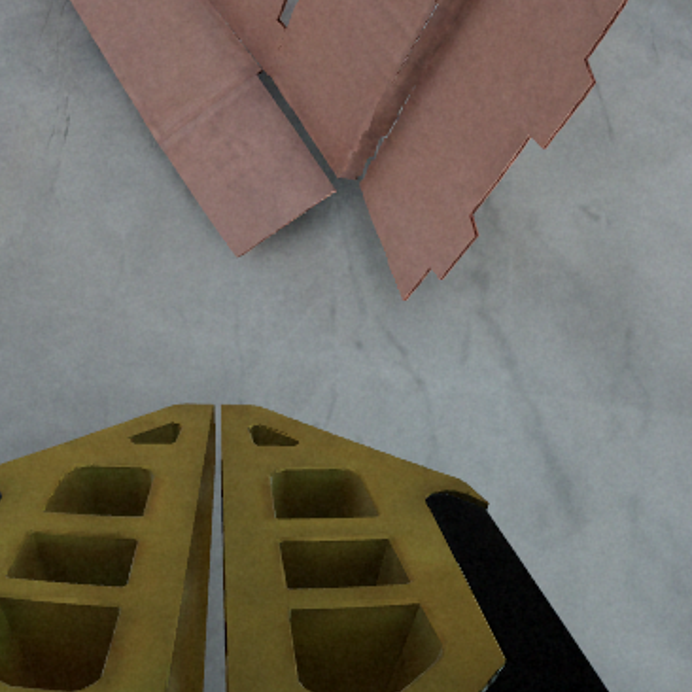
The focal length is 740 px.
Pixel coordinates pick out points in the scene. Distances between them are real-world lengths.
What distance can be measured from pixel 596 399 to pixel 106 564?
0.17 metres

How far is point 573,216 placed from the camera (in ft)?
0.72

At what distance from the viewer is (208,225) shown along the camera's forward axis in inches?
7.95

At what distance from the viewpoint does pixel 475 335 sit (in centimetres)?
20.2

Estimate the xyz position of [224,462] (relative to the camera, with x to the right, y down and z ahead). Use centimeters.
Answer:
(-1.3, 1.2, 7.7)

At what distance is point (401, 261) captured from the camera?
0.18m

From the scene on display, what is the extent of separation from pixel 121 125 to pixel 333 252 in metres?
0.08

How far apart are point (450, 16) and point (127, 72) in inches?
4.55

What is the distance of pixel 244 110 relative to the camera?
8.00 inches

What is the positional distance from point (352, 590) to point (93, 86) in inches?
7.98

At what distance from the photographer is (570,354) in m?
0.20

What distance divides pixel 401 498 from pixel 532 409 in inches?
5.28

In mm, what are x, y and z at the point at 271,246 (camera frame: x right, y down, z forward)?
(-21, -28, 203)

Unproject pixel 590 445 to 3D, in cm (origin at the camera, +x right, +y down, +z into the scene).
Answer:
(6.8, 2.8, 19.7)

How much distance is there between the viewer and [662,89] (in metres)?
0.24

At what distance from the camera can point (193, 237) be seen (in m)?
0.20

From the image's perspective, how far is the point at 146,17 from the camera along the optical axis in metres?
0.21

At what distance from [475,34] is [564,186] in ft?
0.31
